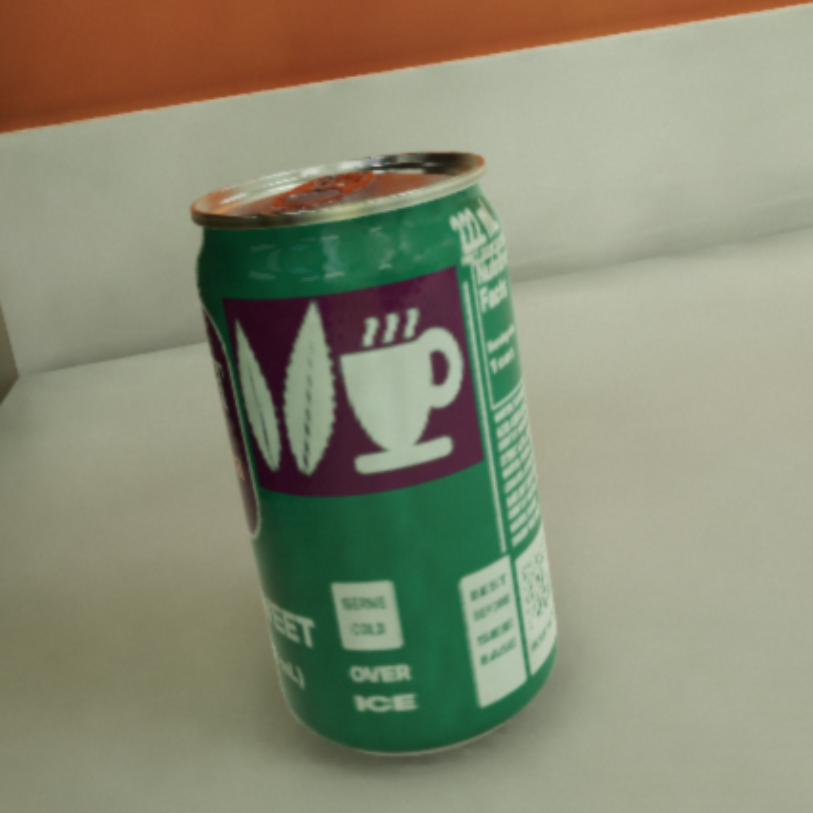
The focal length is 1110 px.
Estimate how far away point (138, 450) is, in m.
0.379
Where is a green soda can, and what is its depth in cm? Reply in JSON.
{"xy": [460, 622], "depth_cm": 19.4}
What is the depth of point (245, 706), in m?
0.227
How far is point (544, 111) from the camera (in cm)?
50.1
